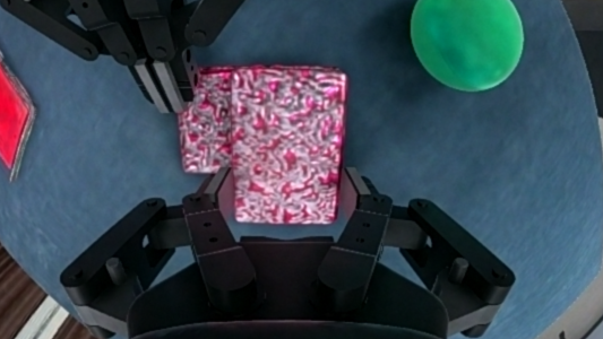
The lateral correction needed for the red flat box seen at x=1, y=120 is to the left.
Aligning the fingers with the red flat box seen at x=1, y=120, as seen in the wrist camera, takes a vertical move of 5.0 centimeters up.
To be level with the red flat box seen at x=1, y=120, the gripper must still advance 0.8 centimeters.
